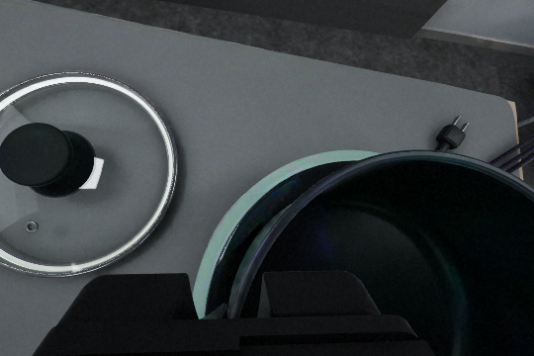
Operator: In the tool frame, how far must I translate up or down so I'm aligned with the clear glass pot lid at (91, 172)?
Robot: Up 4.8 cm
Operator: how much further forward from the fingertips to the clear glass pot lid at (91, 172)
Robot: Around 10.4 cm
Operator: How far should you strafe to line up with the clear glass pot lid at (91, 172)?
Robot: Left 12.4 cm
